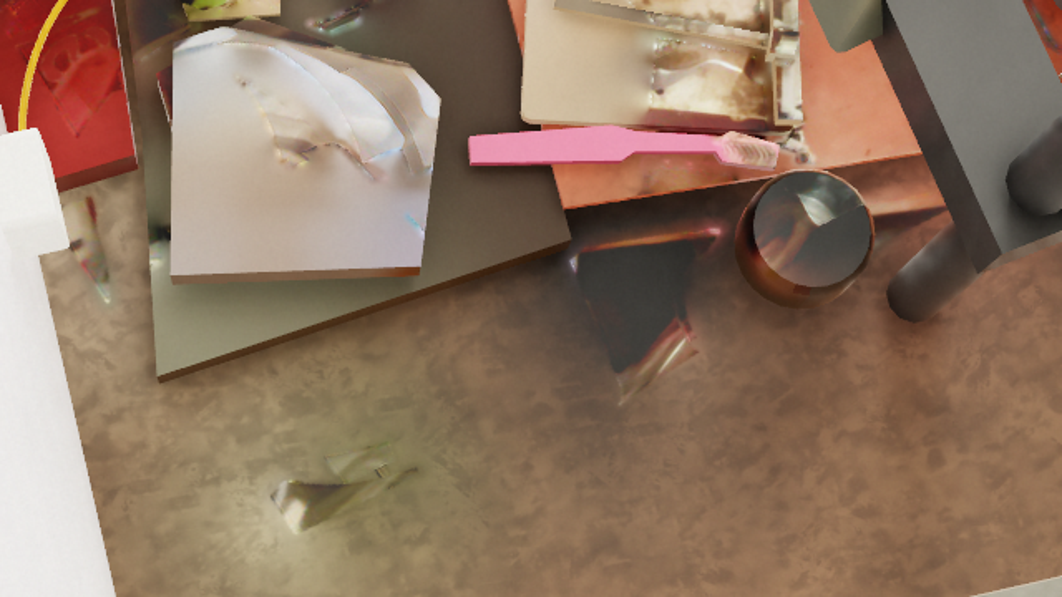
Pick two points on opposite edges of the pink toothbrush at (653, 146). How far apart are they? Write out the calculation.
Real size ≈ 13.8 cm
Endpoints: (468, 144), (778, 149)
Apparent size = √((778 − 468)² + (149 − 144)²) = 310 px
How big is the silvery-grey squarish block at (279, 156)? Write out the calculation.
Real size ≈ 11.0 cm
Endpoints: (172, 155), (432, 159)
Apparent size = √((432 − 172)² + (159 − 155)²) = 260 px
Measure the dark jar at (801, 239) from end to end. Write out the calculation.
Real size ≈ 6.3 cm
Endpoints: (753, 288), (854, 187)
Apparent size = √((854 − 753)² + (288 − 187)²) = 143 px
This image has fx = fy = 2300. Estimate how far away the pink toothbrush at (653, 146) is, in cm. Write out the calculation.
Distance from the camera = focal length × real size ÷ apparent size = 2300 × 13.8 ÷ 310 = 102.4 cm
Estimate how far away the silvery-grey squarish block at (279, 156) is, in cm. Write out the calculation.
Distance from the camera = focal length × real size ÷ apparent size = 2300 × 11.0 ÷ 260 = 97.3 cm
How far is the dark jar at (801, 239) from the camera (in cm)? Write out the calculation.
Distance from the camera = focal length × real size ÷ apparent size = 2300 × 6.3 ÷ 143 = 101.3 cm
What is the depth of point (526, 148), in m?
1.008
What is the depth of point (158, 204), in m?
0.996
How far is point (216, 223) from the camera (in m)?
0.962
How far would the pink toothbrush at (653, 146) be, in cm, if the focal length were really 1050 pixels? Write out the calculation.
Distance from the camera = focal length × real size ÷ apparent size = 1050 × 13.8 ÷ 310 = 46.7 cm
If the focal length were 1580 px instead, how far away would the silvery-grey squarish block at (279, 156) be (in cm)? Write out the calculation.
Distance from the camera = focal length × real size ÷ apparent size = 1580 × 11.0 ÷ 260 = 66.8 cm
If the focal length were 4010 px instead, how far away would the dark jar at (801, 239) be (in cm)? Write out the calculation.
Distance from the camera = focal length × real size ÷ apparent size = 4010 × 6.3 ÷ 143 = 176.7 cm
